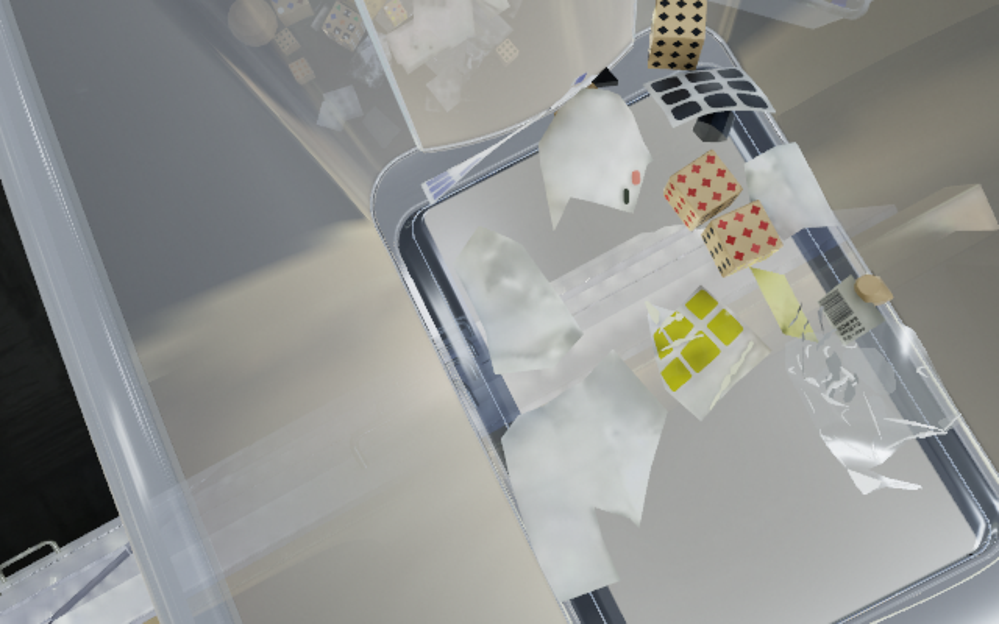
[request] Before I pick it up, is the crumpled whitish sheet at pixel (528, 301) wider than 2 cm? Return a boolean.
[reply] True
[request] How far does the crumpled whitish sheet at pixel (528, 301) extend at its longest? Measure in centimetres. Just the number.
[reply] 8.7
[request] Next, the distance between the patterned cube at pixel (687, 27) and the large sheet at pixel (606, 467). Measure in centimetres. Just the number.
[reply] 25.2
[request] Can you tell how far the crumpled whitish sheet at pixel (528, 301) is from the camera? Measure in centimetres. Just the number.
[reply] 39.3
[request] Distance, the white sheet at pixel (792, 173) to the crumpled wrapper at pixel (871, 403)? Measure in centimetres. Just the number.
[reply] 13.5
